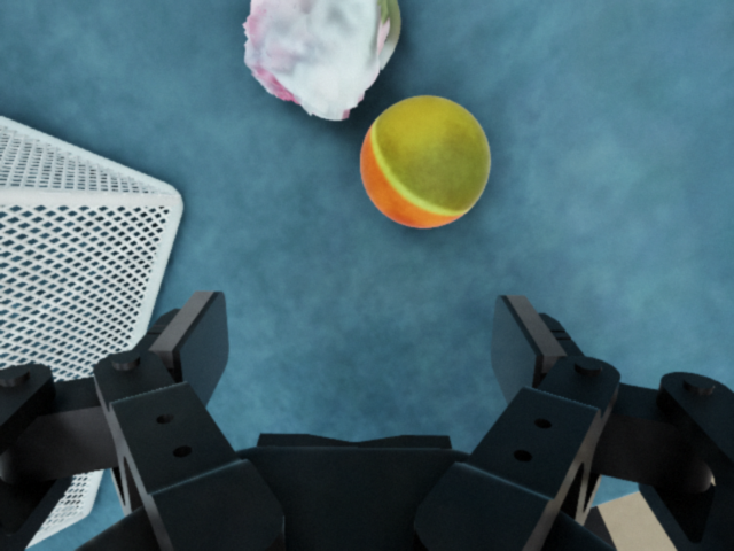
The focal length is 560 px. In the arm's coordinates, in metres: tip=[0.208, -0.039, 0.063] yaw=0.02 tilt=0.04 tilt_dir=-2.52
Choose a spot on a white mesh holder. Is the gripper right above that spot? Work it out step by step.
White mesh holder: pixel (174, 204)
Where the gripper would land: (371, 226)
Offset right in the picture ~ -0.083 m
Offset up in the picture ~ 0.010 m
Picture right, in the arm's axes = (cos(yaw), sin(yaw)) = (cos(0.02), sin(0.02)) = (1.000, 0.020)
Picture up, in the arm's axes = (-sin(yaw), cos(yaw)) = (-0.020, 1.000)
Move = offset right * picture right + offset up * picture up = -0.083 * (1.000, 0.020) + 0.010 * (-0.020, 1.000) = (-0.083, 0.008) m
Goal = tip + move = (0.208, -0.039) + (-0.083, 0.008) = (0.125, -0.031) m
Length of the move = sqrt((-0.083)**2 + 0.008**2) = 0.083 m
Lined up (within 0.02 m)? 0.083 >= 0.02, so no
